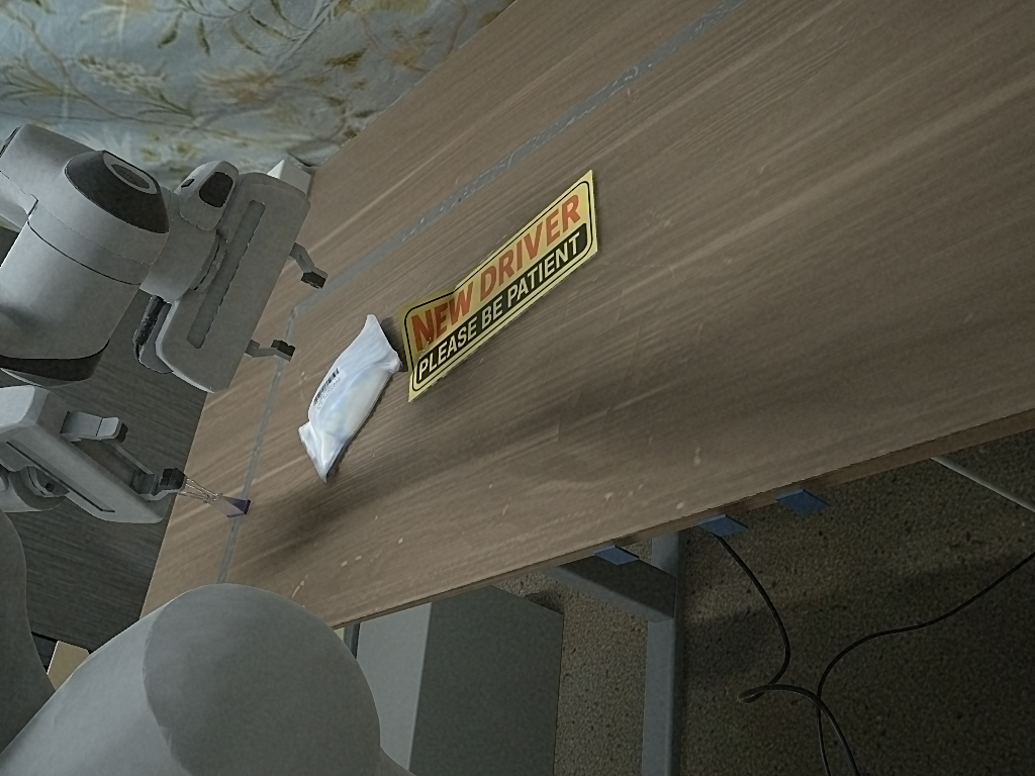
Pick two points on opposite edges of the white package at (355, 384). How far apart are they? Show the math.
True size ~ 15.8 cm
Edge pixels: (310, 456), (386, 337)
Size in the image = sqrt((386 - 310)**2 + (456 - 337)**2) = 141 px
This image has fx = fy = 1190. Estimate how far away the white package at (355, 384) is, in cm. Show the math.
Distance from the camera = focal length * true size / size in the image = 1190 * 15.8 / 141 = 133.3 cm
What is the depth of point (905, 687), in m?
1.678
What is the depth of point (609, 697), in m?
2.136
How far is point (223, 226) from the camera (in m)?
1.039
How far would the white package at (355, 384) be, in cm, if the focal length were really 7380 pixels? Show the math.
Distance from the camera = focal length * true size / size in the image = 7380 * 15.8 / 141 = 827.0 cm
